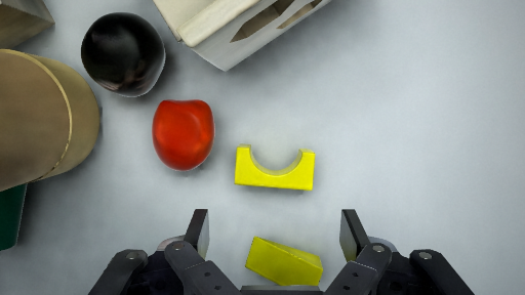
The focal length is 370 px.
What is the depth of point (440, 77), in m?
0.300
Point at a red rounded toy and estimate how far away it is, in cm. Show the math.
Pixel: (184, 151)
Edges: (183, 99), (183, 171)
Span in pixels = 171 - 99 = 72 px
Real span: about 5.3 cm
Depth = focal length * real span / span in pixels = 370 * 5.3 / 72 = 27.2 cm
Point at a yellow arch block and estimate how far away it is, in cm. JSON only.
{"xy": [277, 178], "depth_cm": 28.2}
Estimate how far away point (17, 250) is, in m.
0.326
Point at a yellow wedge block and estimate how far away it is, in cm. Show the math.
Pixel: (287, 266)
Edges: (248, 254), (320, 277)
Span in pixels = sqrt((320 - 248)^2 + (277 - 254)^2) = 76 px
Real span: about 6.5 cm
Depth = focal length * real span / span in pixels = 370 * 6.5 / 76 = 31.6 cm
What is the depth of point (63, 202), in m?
0.320
